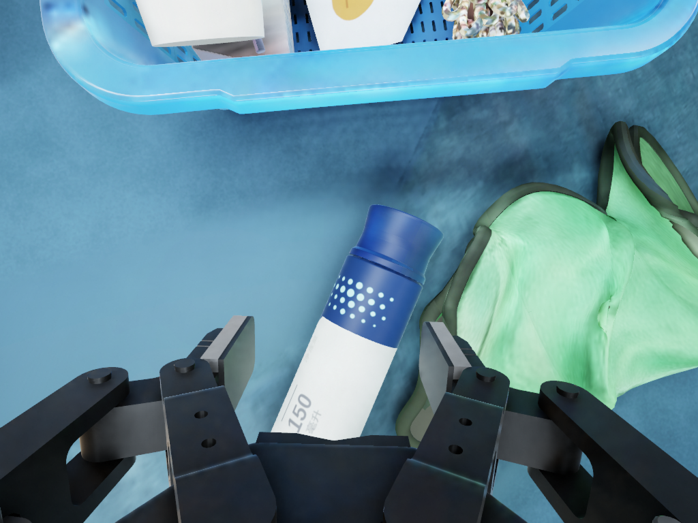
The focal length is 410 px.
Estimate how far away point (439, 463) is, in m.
0.067
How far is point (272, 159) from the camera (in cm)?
26.4
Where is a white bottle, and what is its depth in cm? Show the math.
Position in the image: (344, 402)
Endpoints: (310, 341), (386, 374)
Size in pixels = √((386 − 310)² + (374 − 341)²) = 83 px
Real size ≈ 4.7 cm
Distance = focal length × real size / size in pixels = 410 × 4.7 / 83 = 23.2 cm
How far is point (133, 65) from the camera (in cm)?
15.4
